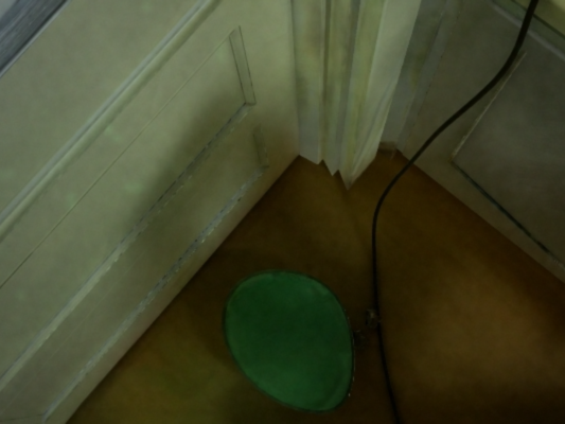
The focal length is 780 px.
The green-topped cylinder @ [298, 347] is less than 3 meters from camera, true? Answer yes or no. Yes
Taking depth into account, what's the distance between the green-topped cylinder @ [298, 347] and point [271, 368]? The distance is about 0.06 meters.
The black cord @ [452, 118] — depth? About 1.13 meters from the camera.
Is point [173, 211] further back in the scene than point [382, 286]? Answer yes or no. No
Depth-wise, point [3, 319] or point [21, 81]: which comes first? That's point [21, 81].
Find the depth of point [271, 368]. Somewhere near 1.44 meters.
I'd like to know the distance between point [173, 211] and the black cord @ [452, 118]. Roughly 0.46 meters.
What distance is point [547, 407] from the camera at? About 1.63 meters.
